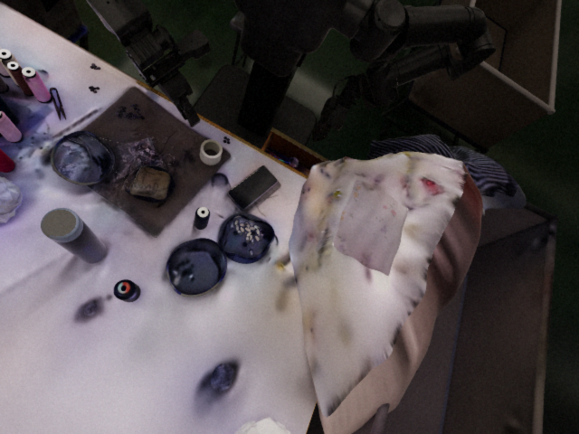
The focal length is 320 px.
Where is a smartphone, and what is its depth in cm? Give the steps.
Location: (242, 198)
Endpoints: (245, 178), (260, 197)
Size in the image = √((260 − 245)² + (197 − 178)²) = 24 px
Actual size ≈ 7.7 cm
Distance from the camera = focal length × actual size / size in the image = 320 × 7.7 / 24 = 102.7 cm
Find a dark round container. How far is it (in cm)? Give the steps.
Location: (200, 270)
Endpoints: (167, 277), (226, 257)
Size in the image = √((226 − 167)² + (277 − 257)²) = 62 px
Actual size ≈ 16.0 cm
Distance from the camera = focal length × actual size / size in the image = 320 × 16.0 / 62 = 82.6 cm
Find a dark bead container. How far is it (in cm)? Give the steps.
Location: (242, 253)
Endpoints: (220, 226), (268, 250)
Size in the image = √((268 − 220)² + (250 − 226)²) = 54 px
Actual size ≈ 15.5 cm
Distance from the camera = focal length × actual size / size in the image = 320 × 15.5 / 54 = 91.9 cm
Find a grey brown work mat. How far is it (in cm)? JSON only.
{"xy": [176, 134], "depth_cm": 99.1}
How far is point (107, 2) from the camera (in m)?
0.584
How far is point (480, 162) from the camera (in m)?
1.229
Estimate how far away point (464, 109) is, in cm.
176.8
